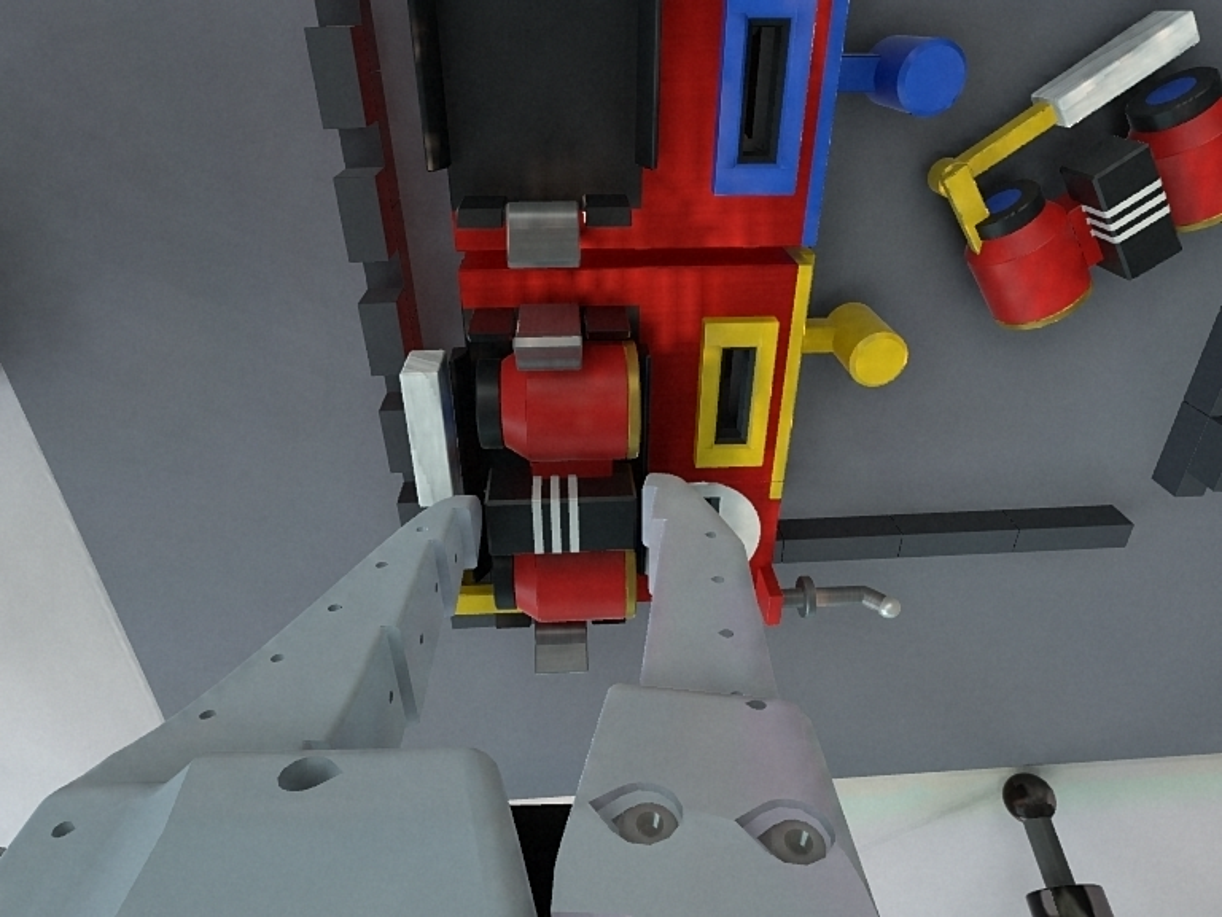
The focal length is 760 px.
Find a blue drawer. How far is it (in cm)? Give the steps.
Location: (918, 88)
Edges: (899, 111), (906, 35)
Span in pixels = √((906 - 899)² + (111 - 35)²) = 76 px
Physical span ≈ 1.4 cm
Distance = focal length × physical span / span in pixels = 760 × 1.4 / 76 = 14.0 cm
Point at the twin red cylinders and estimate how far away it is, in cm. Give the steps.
Location: (1109, 225)
Edges: (1041, 87), (1159, 264)
Span in pixels = √((1159 - 1041)² + (264 - 87)²) = 213 px
Physical span ≈ 4.2 cm
Distance = focal length × physical span / span in pixels = 760 × 4.2 / 213 = 15.0 cm
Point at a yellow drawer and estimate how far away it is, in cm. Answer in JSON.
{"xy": [864, 336], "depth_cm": 15.4}
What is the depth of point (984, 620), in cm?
23.3
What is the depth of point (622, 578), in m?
0.137
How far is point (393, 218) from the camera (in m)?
0.154
